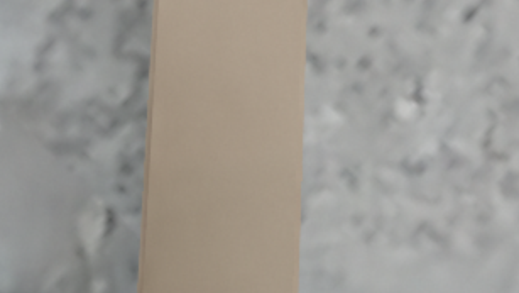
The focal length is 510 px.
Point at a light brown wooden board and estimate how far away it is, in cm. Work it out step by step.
Location: (218, 271)
Endpoints: (145, 131), (302, 136)
Span in pixels = sqrt((302 - 145)^2 + (136 - 131)^2) = 157 px
Real span ≈ 2.0 cm
Depth = focal length * real span / span in pixels = 510 * 2.0 / 157 = 6.5 cm
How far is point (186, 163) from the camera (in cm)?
6.4
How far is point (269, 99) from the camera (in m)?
0.066
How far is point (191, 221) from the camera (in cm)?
6.4
